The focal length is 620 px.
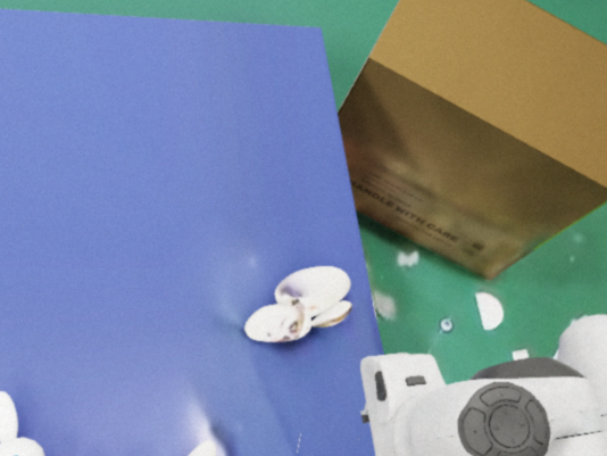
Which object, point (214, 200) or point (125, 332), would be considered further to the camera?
point (214, 200)

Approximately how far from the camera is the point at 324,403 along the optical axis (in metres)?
1.05

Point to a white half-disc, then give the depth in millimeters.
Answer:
(492, 313), 2004 millimeters

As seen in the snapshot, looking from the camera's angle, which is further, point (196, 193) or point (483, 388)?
point (196, 193)

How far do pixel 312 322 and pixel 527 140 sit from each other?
79.5cm

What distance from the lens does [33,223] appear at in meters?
1.05

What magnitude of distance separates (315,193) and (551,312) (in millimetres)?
1226

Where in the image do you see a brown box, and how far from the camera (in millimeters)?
[427, 118], 1600 millimeters

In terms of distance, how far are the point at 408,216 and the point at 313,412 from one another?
3.373 ft

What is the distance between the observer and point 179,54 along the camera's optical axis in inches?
50.03

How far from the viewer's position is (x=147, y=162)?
1153mm

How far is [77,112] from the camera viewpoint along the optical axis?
3.804ft

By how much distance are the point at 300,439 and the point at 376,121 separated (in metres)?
0.95

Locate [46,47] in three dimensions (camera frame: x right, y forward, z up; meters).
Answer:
(-0.502, 1.199, 0.352)

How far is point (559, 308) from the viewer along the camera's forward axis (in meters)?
2.08

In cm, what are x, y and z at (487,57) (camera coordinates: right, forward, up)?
(47.7, 162.1, 44.3)

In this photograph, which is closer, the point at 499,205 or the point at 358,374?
the point at 358,374

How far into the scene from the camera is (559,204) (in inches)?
64.90

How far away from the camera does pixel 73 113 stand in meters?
1.16
